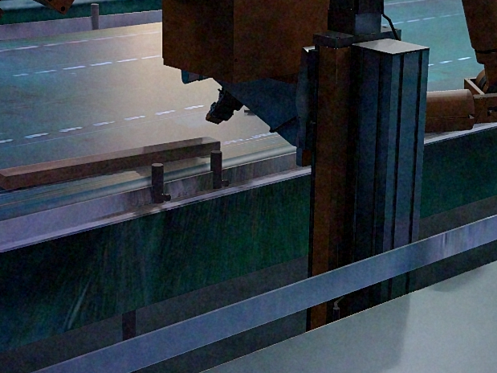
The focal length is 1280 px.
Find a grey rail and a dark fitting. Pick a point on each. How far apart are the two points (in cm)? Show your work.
Grey rail: pixel (95, 214), depth ≈ 205.5 cm
Dark fitting: pixel (217, 174), depth ≈ 222.5 cm
Difference in the image plane ≈ 18.4 cm
Depth difference = 222.5 - 205.5 = 17.0 cm
Distance = √(difference in the image plane² + depth difference²) = √(18.4² + 17.0²) = 25.1 cm
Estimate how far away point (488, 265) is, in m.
1.890
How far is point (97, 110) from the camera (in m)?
2.623
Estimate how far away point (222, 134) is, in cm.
250.2
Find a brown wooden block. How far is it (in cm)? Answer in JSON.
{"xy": [36, 170], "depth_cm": 212.7}
